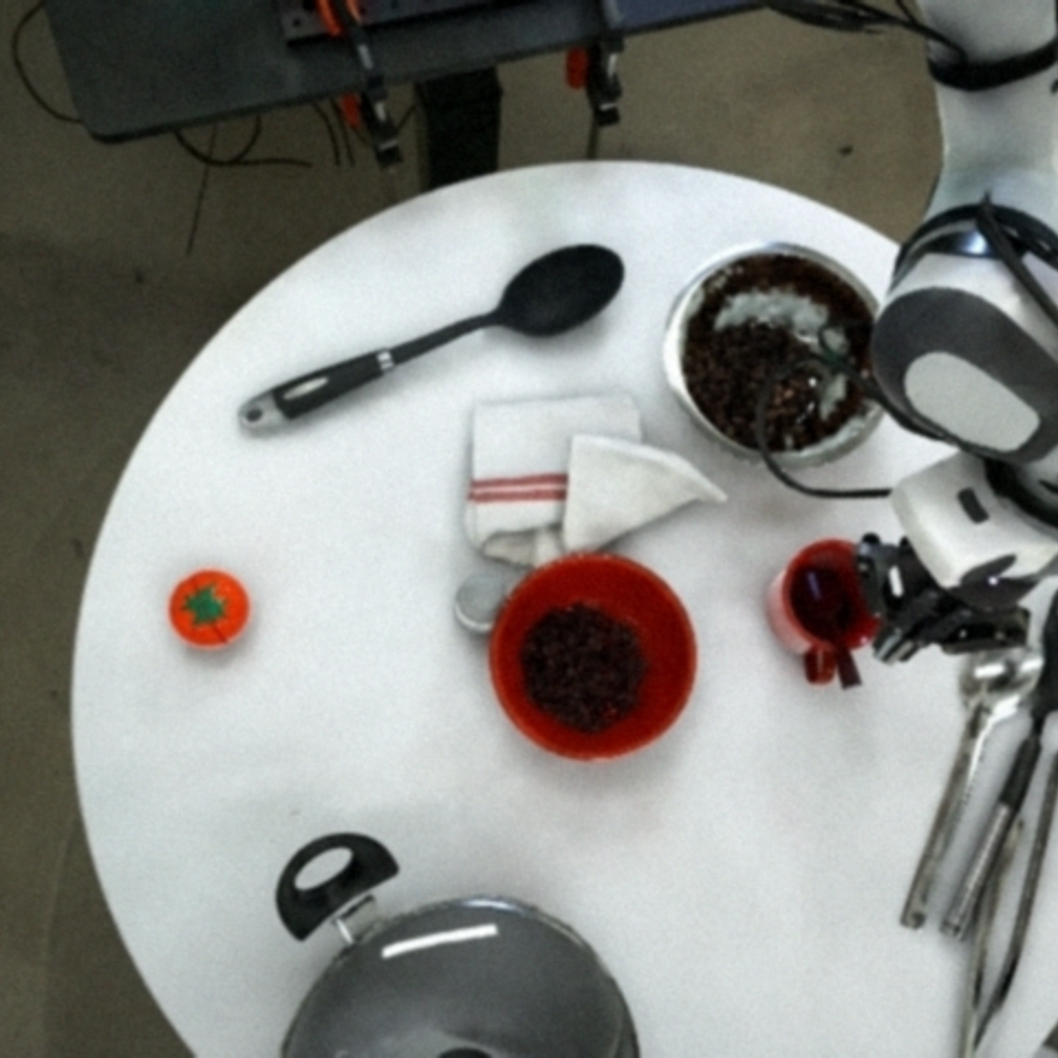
Input: Before I do anything, I need to know how wide the toy tomato is. Report lengths in inches. Roughly is fine.
Output: roughly 2 inches
Input: Before I do anything, I need to know how wide the red bowl seen at (660,686) is. Report lengths in inches. Roughly is fine.
Output: roughly 6 inches
Input: Say the depth of the red bowl seen at (660,686). Report lengths in inches. Roughly is fine.
Output: roughly 38 inches
Input: camera to the black pot seen at (289,902) distance pls
Report lengths in inches. Roughly is fine.
Output: roughly 32 inches
Input: Determine whether the toy tomato or the steel bowl seen at (807,292) is closer to the camera.
Output: the toy tomato
